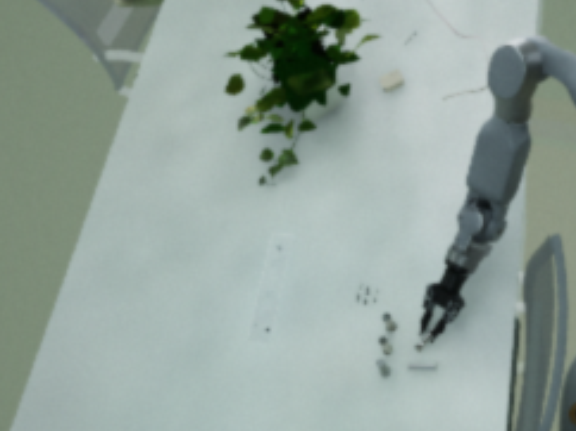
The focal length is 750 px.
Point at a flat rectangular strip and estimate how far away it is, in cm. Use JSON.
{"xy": [260, 313], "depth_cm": 181.7}
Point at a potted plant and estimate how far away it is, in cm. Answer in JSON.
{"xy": [310, 72], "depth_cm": 191.8}
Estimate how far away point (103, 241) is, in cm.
198.9
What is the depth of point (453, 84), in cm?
203.8
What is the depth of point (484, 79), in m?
2.03
